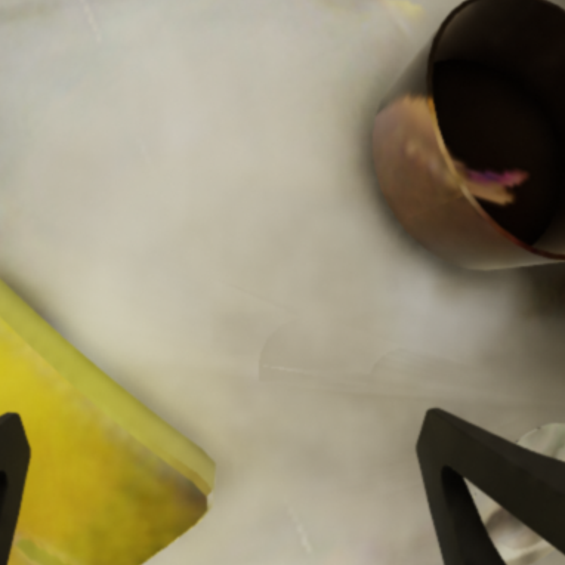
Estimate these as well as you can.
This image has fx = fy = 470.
Prompt: Is the dark pot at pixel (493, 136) beyond where the jaws end up after a 10 centimeters advance along their pointing direction? Write 1 for yes and 0 for no.
Response: 0

Prompt: Please check if the fingers are aligned to point (336, 335) within 2 centimeters. Write 1 for yes and 0 for no.
Response: 0

Prompt: Please say if the dark pot is on the left or right of the tool.
Response: Right

